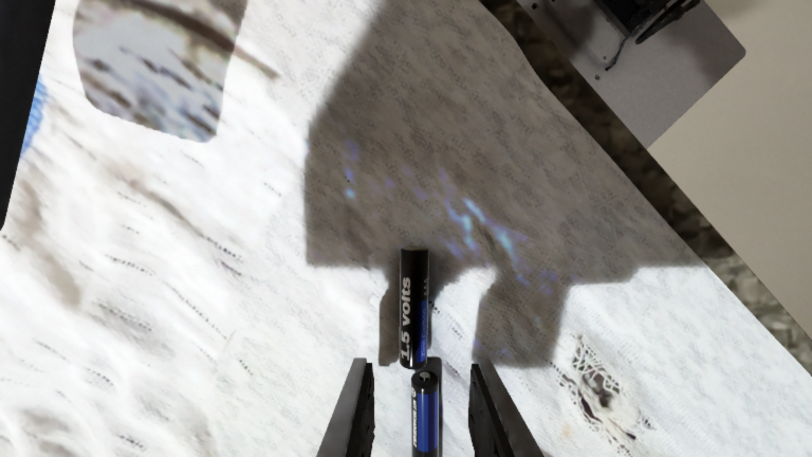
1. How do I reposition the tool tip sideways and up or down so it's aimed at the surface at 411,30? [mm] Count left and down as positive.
(+3, -120)
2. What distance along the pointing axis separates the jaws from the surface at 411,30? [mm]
28
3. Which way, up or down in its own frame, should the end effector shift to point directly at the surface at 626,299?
up
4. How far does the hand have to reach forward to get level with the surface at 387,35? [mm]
28
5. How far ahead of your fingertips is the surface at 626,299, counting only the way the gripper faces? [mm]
20
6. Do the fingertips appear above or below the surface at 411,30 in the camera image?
below
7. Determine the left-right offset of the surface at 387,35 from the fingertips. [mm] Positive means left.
+11
